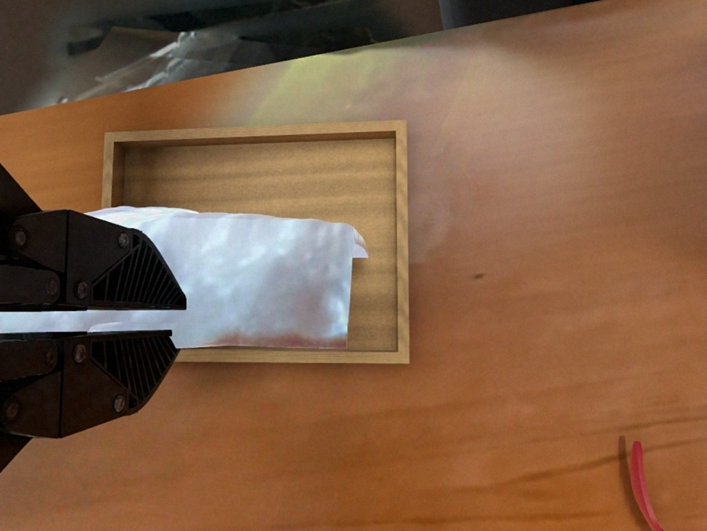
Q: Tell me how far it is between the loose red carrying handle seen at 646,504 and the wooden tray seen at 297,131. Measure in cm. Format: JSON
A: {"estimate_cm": 35.3}
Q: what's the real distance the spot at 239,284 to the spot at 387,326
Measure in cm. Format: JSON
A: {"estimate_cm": 20.4}
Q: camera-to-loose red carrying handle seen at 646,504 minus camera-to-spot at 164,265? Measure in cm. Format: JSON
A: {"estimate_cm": 15.2}
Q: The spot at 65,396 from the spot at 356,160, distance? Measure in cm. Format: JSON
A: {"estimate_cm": 30.4}
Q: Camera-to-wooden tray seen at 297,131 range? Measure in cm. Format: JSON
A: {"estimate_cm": 38.3}
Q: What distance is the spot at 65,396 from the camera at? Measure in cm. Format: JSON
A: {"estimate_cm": 12.1}
